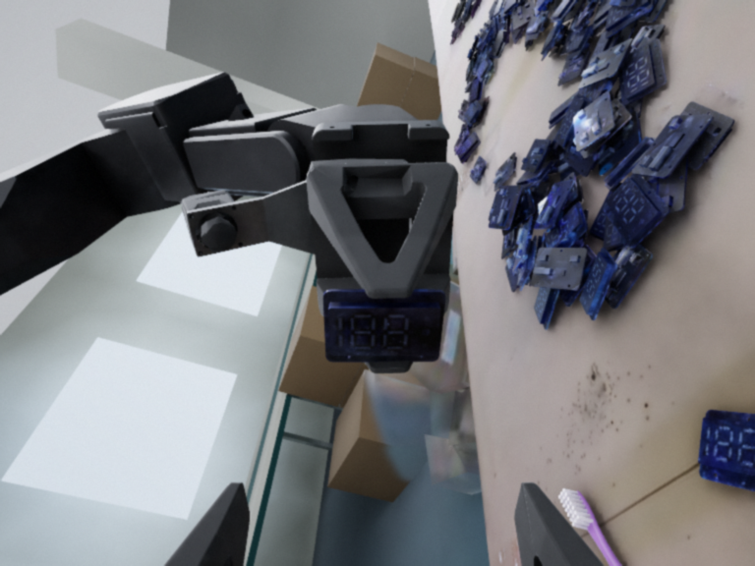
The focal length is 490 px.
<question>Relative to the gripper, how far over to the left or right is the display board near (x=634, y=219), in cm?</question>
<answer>Close to 16.3 cm to the right.</answer>
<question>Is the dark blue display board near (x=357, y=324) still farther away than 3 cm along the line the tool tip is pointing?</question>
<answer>Yes.</answer>
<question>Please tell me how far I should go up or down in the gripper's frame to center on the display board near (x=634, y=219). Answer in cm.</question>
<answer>Move the gripper 2.3 cm down.</answer>
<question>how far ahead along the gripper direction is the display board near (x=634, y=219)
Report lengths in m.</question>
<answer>0.214 m in the pointing direction.</answer>
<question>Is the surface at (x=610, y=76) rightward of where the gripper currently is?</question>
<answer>Yes.</answer>
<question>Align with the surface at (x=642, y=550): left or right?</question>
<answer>The surface at (x=642, y=550)? right.</answer>
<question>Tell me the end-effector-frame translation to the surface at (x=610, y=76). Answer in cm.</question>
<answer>Move 18.1 cm to the right, 4.4 cm up and 33.7 cm forward.</answer>
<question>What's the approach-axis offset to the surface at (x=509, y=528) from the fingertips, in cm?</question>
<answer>14.9 cm.</answer>
